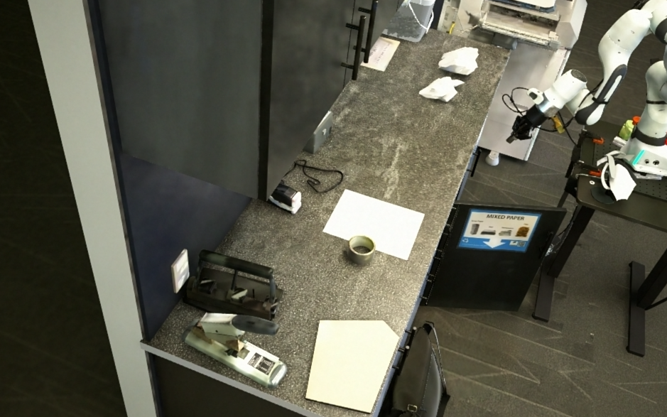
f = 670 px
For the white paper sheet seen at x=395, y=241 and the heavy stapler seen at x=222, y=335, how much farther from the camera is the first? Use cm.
42 centimeters

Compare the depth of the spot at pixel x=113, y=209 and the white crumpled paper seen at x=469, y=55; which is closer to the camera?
The spot at pixel x=113, y=209

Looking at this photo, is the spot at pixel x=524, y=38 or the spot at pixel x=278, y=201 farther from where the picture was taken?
The spot at pixel x=524, y=38

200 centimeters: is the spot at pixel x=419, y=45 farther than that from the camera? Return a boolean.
True

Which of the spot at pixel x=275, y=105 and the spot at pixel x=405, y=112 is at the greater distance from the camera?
The spot at pixel x=405, y=112

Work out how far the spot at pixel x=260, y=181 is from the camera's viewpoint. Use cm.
126 centimeters

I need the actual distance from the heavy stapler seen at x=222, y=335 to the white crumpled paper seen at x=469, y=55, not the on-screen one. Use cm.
174 centimeters

